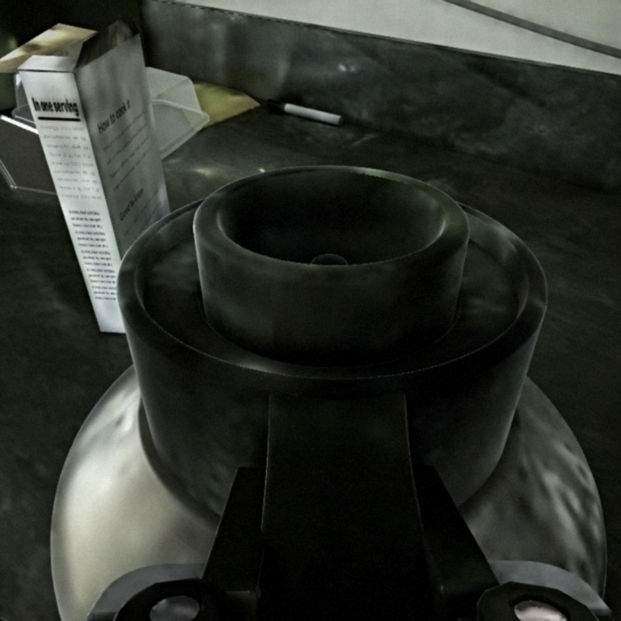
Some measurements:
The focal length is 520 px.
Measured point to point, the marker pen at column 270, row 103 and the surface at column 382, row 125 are 0.167 metres apart.
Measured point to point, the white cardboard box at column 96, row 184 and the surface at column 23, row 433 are 0.145 metres apart.
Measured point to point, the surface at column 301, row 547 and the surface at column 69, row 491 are 0.096 metres apart.
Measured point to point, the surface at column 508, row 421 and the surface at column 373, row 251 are 0.052 metres apart.
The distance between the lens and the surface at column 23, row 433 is 0.292 metres.
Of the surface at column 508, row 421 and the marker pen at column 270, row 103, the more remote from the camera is the marker pen at column 270, row 103.
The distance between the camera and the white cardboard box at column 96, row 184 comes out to 0.289 metres.
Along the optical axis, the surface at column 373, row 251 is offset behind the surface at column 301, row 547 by 0.065 metres.
